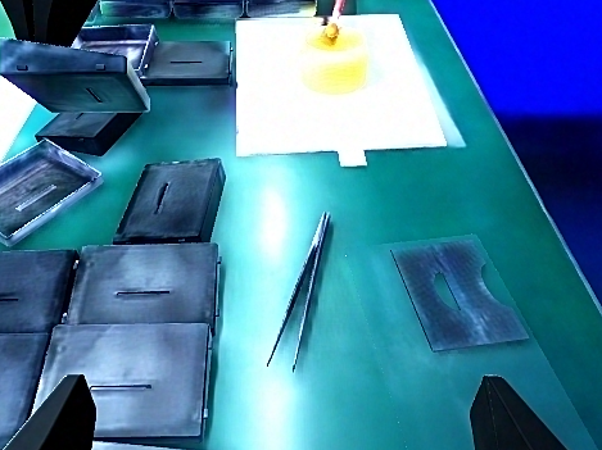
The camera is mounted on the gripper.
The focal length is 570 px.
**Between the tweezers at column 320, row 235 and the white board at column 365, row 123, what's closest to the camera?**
That's the tweezers.

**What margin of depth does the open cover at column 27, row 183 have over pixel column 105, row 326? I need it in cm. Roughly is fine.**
The open cover at column 27, row 183 is farther by 10 centimeters.

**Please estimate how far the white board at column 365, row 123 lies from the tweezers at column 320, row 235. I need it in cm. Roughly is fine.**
14 centimeters or so.

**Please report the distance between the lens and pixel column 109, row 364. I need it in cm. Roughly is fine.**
Somewhere near 27 centimeters.

